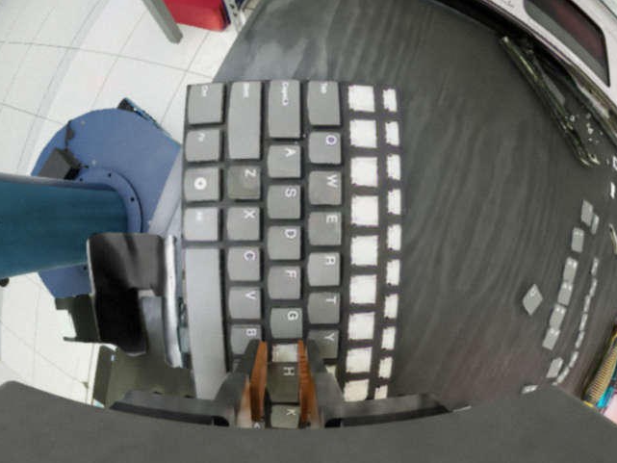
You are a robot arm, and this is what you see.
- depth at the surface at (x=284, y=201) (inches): 5
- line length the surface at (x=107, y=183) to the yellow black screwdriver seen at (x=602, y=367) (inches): 33
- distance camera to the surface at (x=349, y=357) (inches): 6
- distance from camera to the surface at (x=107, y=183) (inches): 23
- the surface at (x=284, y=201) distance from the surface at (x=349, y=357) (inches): 3
